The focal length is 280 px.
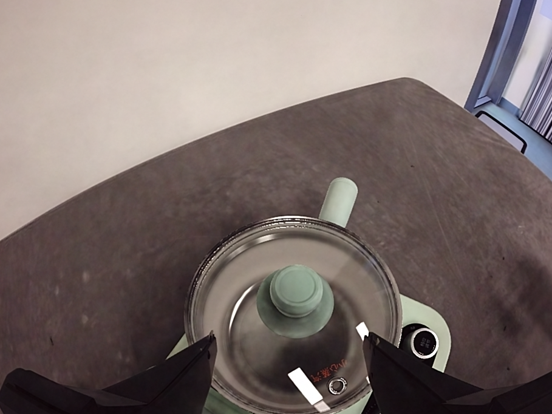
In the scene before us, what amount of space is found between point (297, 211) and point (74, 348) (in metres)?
0.39

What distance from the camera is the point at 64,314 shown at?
0.31 metres

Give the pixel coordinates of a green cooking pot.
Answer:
(343, 204)

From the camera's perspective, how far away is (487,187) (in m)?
0.44

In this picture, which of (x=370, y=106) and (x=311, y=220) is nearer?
(x=311, y=220)

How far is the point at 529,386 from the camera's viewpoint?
0.102 ft

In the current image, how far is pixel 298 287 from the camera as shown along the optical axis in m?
0.15

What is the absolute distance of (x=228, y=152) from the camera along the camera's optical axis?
51.0 cm

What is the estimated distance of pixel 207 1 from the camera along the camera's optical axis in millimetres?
352

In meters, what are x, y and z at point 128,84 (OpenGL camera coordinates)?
(-0.246, 0.201, -0.384)

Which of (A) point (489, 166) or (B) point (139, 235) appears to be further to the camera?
(A) point (489, 166)

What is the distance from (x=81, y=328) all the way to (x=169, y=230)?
20.3 cm

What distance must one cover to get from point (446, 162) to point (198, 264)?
0.50 m

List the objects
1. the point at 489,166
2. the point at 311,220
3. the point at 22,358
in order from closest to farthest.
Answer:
1. the point at 311,220
2. the point at 22,358
3. the point at 489,166

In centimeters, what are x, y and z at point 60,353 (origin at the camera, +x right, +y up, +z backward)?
(-30.8, -20.7, -27.1)

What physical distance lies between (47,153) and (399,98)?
0.80 m

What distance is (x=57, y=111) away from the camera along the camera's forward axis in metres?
0.34

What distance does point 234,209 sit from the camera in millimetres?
424
